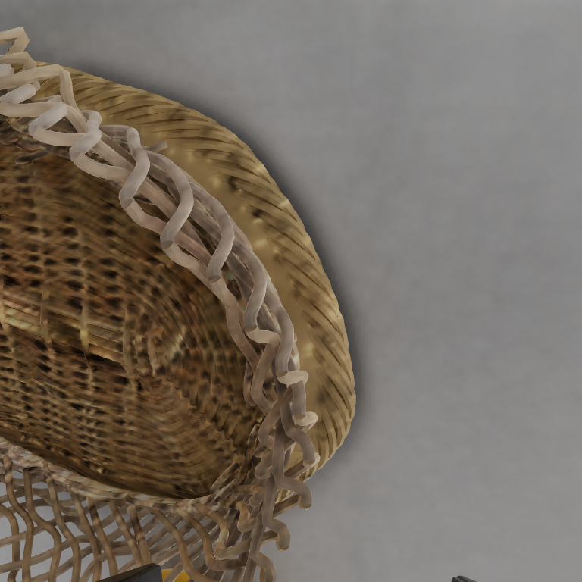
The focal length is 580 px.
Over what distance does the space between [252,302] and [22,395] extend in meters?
0.201

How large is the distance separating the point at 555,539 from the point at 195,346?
15.8cm

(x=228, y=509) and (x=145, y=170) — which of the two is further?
(x=228, y=509)

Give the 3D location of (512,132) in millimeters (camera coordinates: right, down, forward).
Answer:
(67, -48, 175)

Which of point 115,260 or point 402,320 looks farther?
point 115,260

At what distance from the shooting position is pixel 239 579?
0.722 feet

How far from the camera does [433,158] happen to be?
187 millimetres

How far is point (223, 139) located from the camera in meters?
0.203

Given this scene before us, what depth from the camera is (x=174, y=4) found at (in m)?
0.205

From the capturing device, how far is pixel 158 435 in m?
0.273

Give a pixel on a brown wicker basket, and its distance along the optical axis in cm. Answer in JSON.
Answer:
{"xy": [125, 234], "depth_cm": 23.7}

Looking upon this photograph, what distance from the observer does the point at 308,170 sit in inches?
8.12

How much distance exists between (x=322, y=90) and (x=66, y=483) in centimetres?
23.2

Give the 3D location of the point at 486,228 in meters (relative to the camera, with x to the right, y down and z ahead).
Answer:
(0.063, -0.020, 0.188)

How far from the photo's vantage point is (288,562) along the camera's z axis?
11.16 inches

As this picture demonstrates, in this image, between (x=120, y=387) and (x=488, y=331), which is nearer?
(x=488, y=331)

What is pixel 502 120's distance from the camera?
0.573 feet

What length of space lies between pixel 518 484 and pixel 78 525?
0.213 metres
